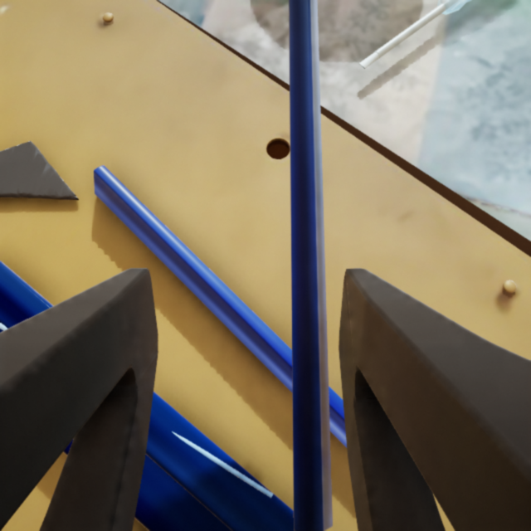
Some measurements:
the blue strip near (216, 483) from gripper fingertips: 8.7 centimetres
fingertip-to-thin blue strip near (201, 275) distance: 8.9 centimetres
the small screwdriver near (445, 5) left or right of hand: right
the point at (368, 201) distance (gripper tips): 11.7 centimetres
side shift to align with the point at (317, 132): right by 1.2 centimetres
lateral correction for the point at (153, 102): left
